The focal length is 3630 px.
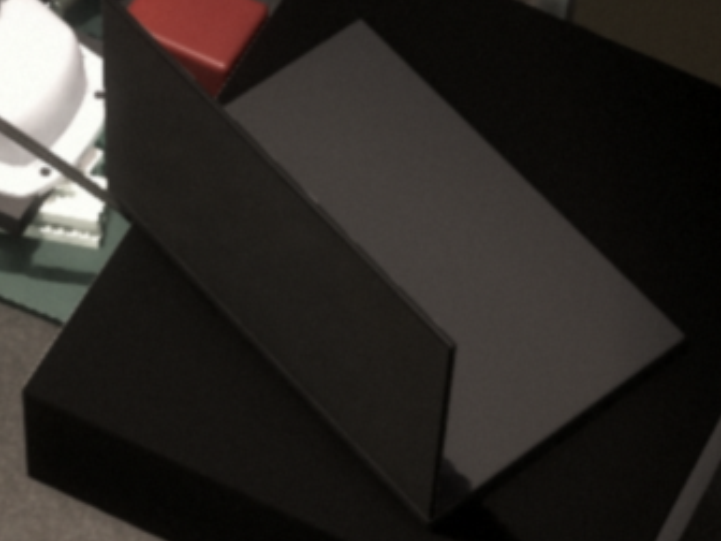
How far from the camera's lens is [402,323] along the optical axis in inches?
90.92

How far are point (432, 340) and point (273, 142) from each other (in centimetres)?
37.6

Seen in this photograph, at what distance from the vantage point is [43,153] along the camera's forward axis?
99.95 inches

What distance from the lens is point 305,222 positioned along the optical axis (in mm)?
2345

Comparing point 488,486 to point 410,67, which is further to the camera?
point 410,67

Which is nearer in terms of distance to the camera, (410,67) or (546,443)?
(546,443)

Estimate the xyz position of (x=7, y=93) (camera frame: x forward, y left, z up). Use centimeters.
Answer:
(262.7, 25.4, 12.7)

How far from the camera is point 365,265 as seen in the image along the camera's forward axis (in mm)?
2306

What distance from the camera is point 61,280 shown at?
2.696m

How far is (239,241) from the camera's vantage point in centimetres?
245.4

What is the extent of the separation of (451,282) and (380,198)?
86mm

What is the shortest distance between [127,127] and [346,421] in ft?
0.828

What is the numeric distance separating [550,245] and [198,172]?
0.284 metres

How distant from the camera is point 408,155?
261.9 centimetres

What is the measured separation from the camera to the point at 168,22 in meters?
2.747

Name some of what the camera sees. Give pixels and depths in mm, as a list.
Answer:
- laptop (342,155): 2617 mm

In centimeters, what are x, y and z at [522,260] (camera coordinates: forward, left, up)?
(257.4, -11.5, 0.7)
